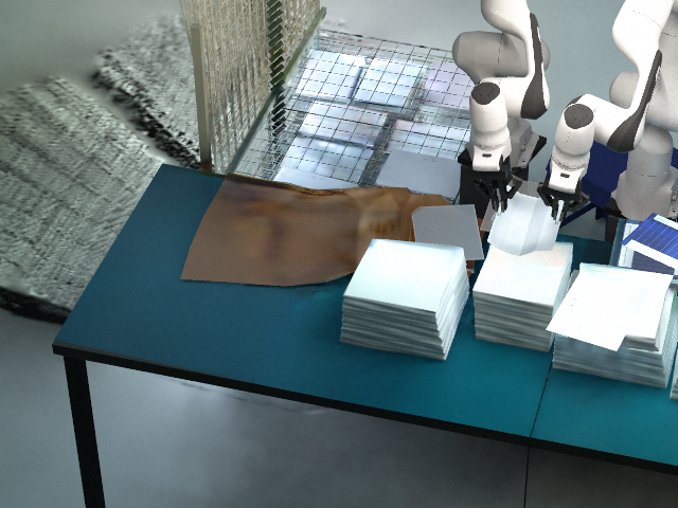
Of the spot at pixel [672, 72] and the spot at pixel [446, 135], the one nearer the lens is the spot at pixel [672, 72].
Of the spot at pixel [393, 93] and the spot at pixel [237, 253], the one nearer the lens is the spot at pixel [237, 253].
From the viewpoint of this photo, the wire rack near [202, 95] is 488 centimetres away.
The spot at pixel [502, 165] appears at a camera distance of 432 centimetres.
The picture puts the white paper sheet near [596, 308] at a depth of 429 centimetres.
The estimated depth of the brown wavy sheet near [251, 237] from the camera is 473 centimetres.
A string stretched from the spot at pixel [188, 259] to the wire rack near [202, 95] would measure 49 centimetres.
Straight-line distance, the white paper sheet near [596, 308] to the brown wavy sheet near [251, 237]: 96 centimetres.
